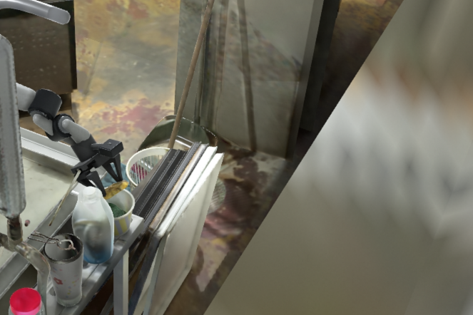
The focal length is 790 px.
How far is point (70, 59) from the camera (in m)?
3.300
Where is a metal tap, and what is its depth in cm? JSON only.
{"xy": [14, 241], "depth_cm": 164.6}
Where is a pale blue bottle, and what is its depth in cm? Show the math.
Location: (99, 228)
Edge pixels: (72, 225), (114, 225)
Size in the image = 114 - 72 = 42 px
Actual size: about 9.6 cm
Depth = focal length * actual size / size in the image = 790 * 9.6 / 42 = 180.6 cm
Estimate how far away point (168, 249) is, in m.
2.383
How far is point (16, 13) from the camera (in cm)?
307.5
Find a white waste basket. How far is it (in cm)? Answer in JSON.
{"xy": [165, 150], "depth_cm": 297.6}
